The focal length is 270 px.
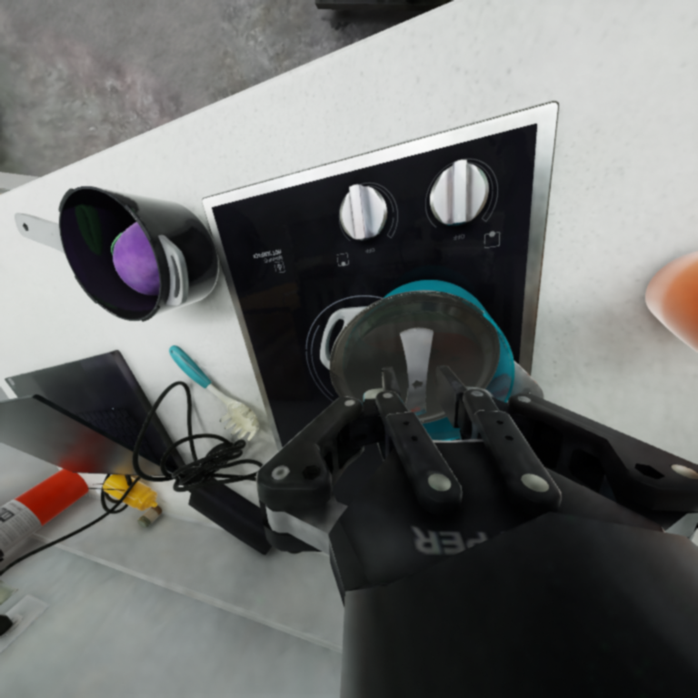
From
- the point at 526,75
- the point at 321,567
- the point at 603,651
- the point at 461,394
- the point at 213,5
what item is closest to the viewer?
the point at 603,651

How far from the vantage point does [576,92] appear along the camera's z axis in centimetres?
17.0

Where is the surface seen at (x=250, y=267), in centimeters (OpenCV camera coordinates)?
(-10.4, -8.6, 28.2)

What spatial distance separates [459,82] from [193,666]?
70.4cm

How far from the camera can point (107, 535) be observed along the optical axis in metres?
0.55

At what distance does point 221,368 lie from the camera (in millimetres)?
359

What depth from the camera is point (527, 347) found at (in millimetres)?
231

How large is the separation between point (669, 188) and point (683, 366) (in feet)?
0.44

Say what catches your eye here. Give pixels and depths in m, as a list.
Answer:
- pasta spoon (238, 411): 0.378 m
- fire extinguisher (44, 501): 0.576 m
- black pot (178, 265): 0.224 m
- stove knob (359, 203): 0.208 m

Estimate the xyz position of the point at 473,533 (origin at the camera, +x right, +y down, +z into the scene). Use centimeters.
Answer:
(3.0, 4.5, 6.5)

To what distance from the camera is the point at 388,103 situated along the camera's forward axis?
0.20 metres

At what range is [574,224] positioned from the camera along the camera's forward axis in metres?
0.20

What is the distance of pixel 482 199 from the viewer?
0.646 ft

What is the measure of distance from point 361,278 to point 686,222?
226mm

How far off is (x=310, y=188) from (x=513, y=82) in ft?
0.52

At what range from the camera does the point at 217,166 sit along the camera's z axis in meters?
0.26

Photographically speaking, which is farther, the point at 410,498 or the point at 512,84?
the point at 512,84

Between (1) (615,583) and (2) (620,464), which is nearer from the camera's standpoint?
(1) (615,583)
